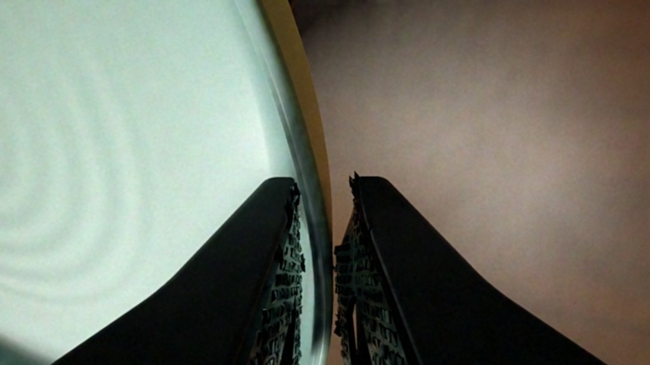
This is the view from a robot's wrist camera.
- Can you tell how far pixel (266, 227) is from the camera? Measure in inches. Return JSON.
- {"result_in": 2.3}
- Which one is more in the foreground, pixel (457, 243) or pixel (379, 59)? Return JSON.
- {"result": "pixel (379, 59)"}
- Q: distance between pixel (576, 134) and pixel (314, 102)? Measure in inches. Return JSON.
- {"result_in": 3.2}
